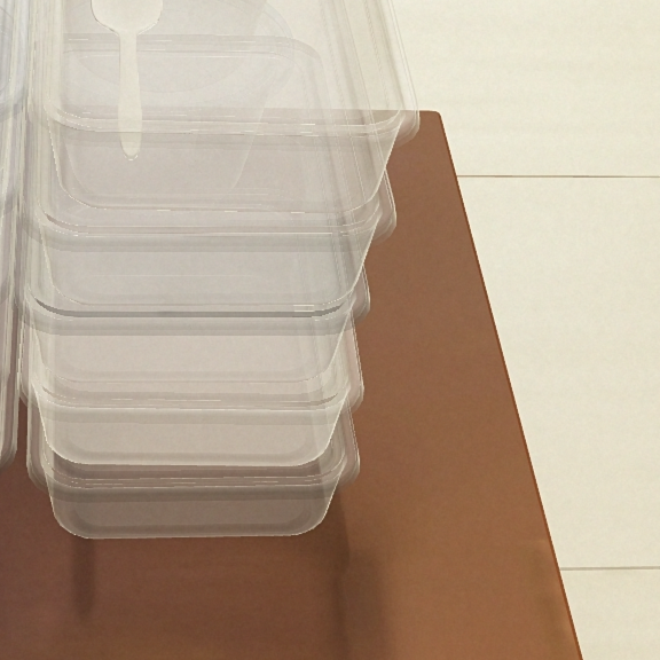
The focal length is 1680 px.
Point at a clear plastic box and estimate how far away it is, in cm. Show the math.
Location: (183, 273)
Edges: (19, 198), (364, 259)
Apparent span = √((364 − 19)² + (259 − 198)²) = 350 px
Physical span ≈ 10.9 cm
Depth = focal length × physical span / apparent span = 1680 × 10.9 / 350 = 52.3 cm
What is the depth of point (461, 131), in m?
1.33
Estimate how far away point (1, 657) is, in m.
0.57
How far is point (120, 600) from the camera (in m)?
0.59
